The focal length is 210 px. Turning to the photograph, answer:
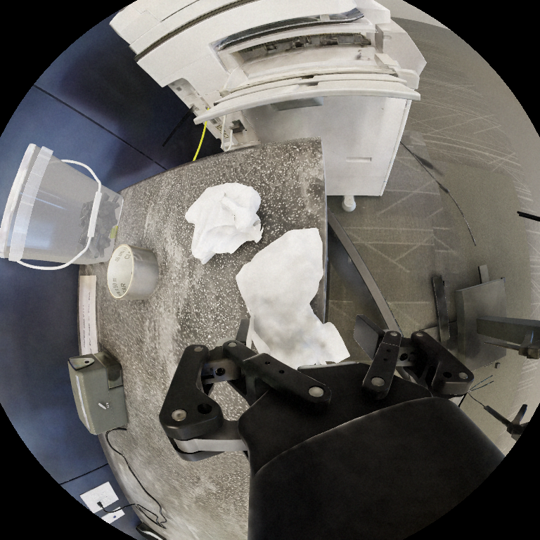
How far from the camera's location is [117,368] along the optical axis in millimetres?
289

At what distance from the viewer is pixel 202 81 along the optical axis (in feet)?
1.210

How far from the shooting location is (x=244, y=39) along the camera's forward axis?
0.249 meters

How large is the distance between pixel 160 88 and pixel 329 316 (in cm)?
135.8

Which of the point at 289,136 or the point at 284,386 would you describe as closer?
the point at 284,386

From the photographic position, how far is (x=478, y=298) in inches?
25.86

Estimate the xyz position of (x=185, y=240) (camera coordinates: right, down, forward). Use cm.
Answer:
(-11.9, -4.2, 27.5)

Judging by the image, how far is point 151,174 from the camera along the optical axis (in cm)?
64.1

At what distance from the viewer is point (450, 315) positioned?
790 millimetres

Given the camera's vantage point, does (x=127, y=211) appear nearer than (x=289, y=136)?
Yes

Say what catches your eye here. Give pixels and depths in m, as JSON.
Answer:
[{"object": "white crumpled tissue", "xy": [286, 323], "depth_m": 0.155}, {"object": "long paper strip", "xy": [86, 300], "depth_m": 0.369}, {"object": "grey box", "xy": [98, 392], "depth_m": 0.240}, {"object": "clear plastic bucket", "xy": [56, 214], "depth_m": 0.202}, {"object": "grey tape roll", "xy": [117, 271], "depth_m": 0.281}]

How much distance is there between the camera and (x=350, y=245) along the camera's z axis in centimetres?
37.5

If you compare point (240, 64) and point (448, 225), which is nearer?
point (240, 64)

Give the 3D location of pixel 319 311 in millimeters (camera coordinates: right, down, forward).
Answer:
(51, 43, 208)

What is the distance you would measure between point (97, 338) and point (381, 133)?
39.31 inches

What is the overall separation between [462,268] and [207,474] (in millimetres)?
1342

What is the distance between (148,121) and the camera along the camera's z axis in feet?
1.835

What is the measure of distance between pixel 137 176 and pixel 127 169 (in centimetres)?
5.2
